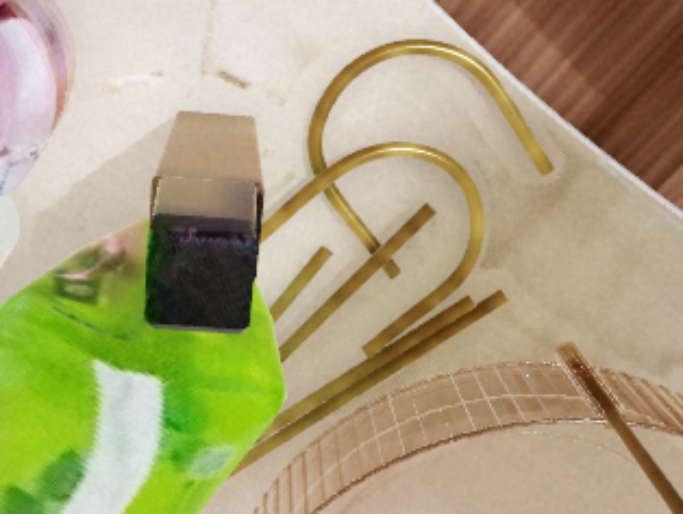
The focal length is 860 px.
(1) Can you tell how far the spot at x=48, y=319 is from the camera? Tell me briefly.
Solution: Depth: 9.3 in.
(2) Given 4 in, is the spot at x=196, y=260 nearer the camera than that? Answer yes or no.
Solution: no
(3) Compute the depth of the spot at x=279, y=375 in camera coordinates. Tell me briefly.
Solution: Looks like 10.4 in.
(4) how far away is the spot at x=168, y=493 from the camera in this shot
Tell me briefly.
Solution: Roughly 10.3 in.
